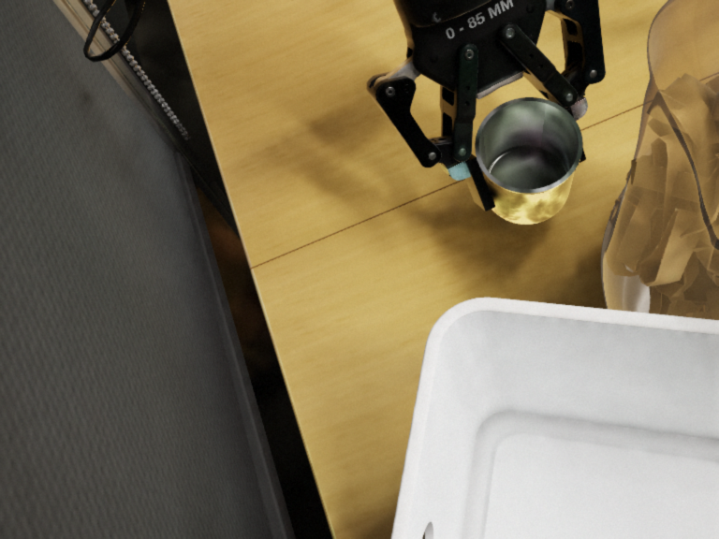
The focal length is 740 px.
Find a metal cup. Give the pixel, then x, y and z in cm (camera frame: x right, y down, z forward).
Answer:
(539, 137), at (11.8, -8.7, 48.6)

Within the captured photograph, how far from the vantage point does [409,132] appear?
17.06 inches

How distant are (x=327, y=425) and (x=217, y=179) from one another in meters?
1.071

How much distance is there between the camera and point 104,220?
0.451 m

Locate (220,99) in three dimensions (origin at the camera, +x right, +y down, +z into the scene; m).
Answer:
(-0.116, -0.142, 0.622)

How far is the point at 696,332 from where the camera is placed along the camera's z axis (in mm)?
304

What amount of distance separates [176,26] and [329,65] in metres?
0.159

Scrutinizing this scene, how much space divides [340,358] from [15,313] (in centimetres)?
23.8

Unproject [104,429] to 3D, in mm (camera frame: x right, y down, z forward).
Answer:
(-119, 75, 348)

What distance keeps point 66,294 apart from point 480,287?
0.265 m

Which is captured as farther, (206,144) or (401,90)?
(206,144)

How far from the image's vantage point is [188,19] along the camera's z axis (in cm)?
67.0

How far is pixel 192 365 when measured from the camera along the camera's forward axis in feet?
1.663

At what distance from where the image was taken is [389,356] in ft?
1.630

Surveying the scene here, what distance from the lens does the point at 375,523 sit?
0.454 metres

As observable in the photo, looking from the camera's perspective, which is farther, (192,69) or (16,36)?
(192,69)

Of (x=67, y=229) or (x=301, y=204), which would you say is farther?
(x=301, y=204)

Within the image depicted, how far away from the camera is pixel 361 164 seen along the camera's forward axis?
0.565 meters
